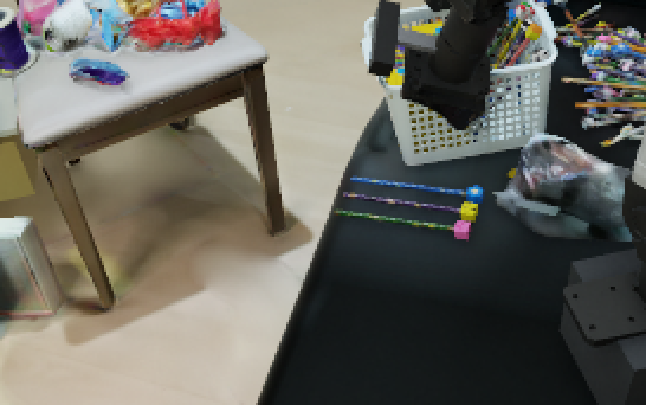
Operator: How far away does the point at (74, 200) sit from the point where this was shot?
Robot: The z-distance from the camera to the point at (74, 200) is 1.49 m.
Operator: The white board at (36, 280) — depth?
Robot: The range from the camera to the white board at (36, 280) is 1.60 m.
Operator: If you measured straight from the point at (48, 88) to the white board at (36, 280) with a ruler, what would you get?
Robot: Taking depth into account, the point at (48, 88) and the white board at (36, 280) are 0.38 m apart.
Operator: If I'm looking through this camera, how far away is the point at (48, 88)?
Robot: The camera sees the point at (48, 88) at a depth of 1.43 m.
Operator: If I'm looking through this camera, how far away is the point at (65, 129)?
Robot: Relative to the camera, the point at (65, 129) sits at a depth of 1.38 m.
